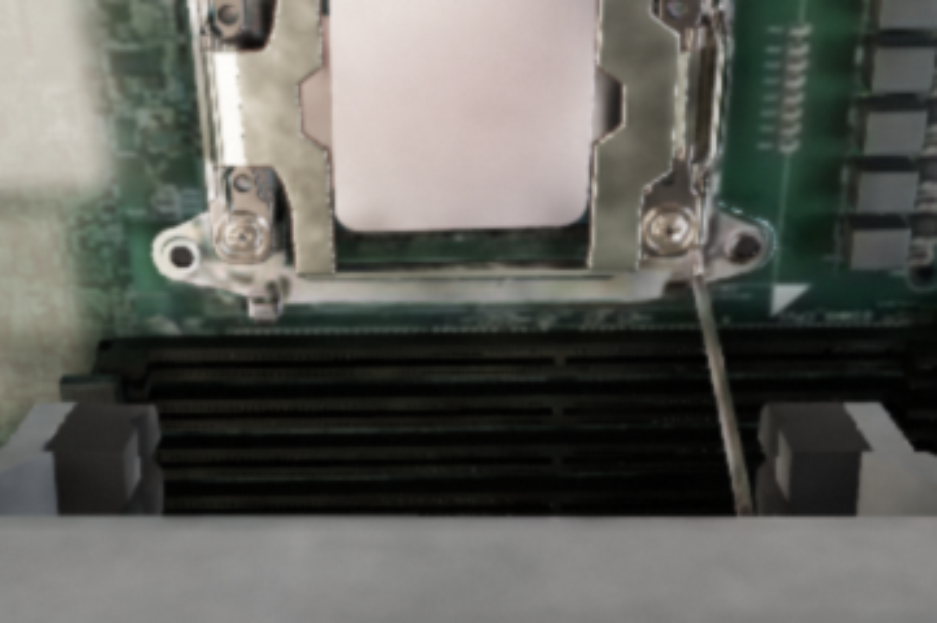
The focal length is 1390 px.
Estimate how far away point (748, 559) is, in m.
0.119
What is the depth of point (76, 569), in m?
0.118
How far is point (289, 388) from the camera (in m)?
0.243
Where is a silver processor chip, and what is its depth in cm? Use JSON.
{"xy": [489, 84], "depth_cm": 21.4}
